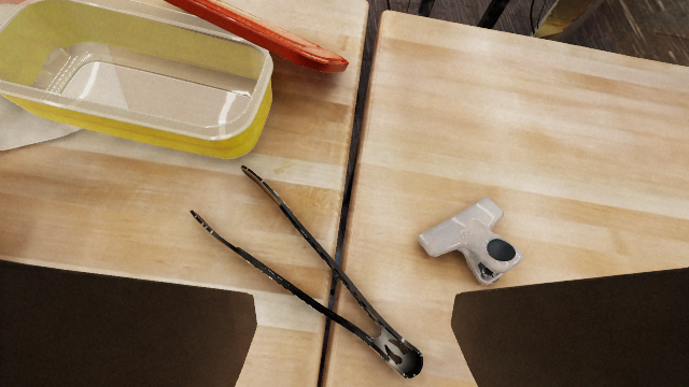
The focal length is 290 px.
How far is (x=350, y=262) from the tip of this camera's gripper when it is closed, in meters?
0.189

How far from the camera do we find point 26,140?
281mm

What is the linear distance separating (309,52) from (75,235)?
261mm

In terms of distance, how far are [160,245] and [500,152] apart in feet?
1.168

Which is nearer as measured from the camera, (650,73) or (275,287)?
(275,287)

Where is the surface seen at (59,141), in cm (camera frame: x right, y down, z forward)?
(-27.8, -5.1, 28.7)

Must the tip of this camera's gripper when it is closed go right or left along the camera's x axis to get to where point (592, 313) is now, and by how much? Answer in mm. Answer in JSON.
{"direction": "right", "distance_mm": 30}

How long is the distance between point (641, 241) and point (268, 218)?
381mm

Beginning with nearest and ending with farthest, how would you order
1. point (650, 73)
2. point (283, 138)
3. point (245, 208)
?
point (245, 208)
point (283, 138)
point (650, 73)

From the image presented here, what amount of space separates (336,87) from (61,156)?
282 mm

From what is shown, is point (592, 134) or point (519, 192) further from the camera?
point (592, 134)

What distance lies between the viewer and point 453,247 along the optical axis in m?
0.262

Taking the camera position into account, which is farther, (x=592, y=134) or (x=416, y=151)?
(x=592, y=134)

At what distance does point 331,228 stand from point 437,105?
0.193 meters

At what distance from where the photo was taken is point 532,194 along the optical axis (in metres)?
0.313

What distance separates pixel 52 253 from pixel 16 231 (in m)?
0.039

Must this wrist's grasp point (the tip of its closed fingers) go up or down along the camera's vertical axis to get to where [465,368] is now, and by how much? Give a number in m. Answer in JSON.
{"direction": "down", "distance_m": 0.115}

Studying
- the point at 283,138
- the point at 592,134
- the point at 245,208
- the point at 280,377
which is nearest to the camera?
the point at 280,377

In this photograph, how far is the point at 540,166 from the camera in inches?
12.85

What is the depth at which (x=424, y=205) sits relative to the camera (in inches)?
11.70

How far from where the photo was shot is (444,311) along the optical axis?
0.263 m

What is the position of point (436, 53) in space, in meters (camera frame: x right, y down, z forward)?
(0.117, -0.178, 0.373)

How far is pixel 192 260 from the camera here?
25.9 cm

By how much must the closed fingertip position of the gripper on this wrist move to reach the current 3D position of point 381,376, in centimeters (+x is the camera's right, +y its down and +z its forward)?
(2.8, 11.7, 15.6)

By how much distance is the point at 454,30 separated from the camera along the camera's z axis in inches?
15.35

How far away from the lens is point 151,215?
10.62 inches

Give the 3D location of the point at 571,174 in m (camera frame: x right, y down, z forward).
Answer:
(0.251, -0.021, 0.326)
